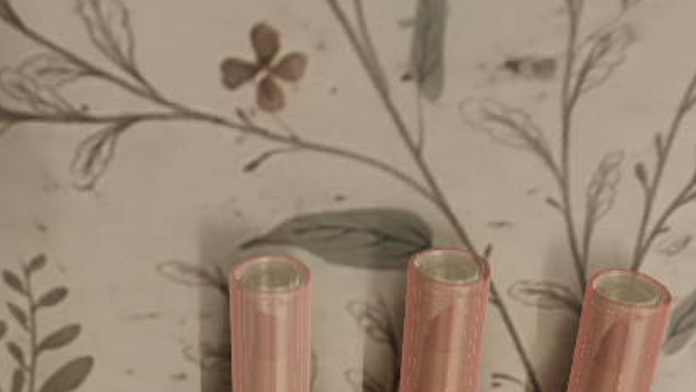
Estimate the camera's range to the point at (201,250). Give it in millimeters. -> 160 millimeters
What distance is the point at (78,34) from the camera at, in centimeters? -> 14.2 centimeters
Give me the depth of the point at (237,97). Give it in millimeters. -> 148 millimeters
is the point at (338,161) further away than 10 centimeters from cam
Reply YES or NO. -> YES
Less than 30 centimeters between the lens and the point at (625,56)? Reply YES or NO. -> YES
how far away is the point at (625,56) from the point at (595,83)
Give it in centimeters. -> 0.6 centimeters
